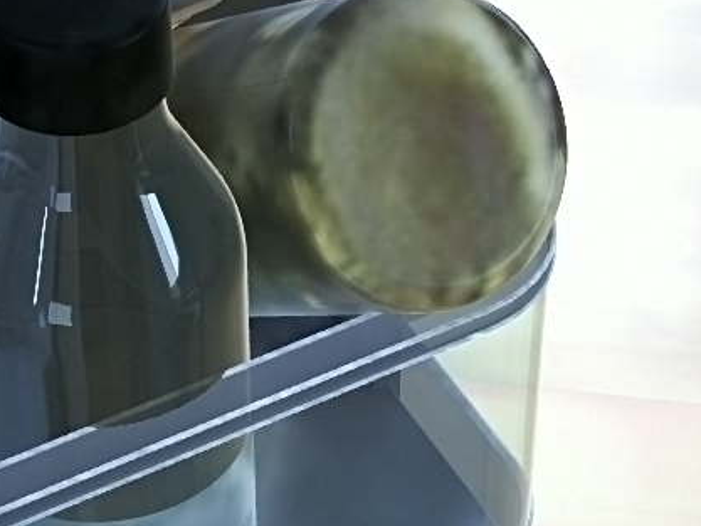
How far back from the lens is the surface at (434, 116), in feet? 1.6 feet
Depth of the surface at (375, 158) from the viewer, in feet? 1.6 feet
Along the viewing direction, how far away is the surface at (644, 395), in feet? 6.3 feet
